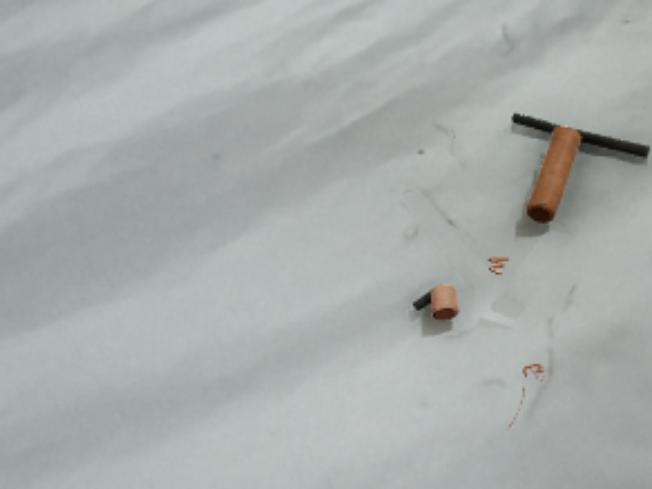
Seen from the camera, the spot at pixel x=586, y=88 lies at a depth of 291 mm.
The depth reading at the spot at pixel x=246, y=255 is 277 mm.
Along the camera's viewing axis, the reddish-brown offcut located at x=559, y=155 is 268 mm out.
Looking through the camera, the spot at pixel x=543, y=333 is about 246 mm away.
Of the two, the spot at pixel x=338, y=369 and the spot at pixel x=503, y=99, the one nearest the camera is the spot at pixel x=338, y=369.
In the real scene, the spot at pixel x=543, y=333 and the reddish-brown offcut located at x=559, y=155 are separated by 49 mm, point to point.
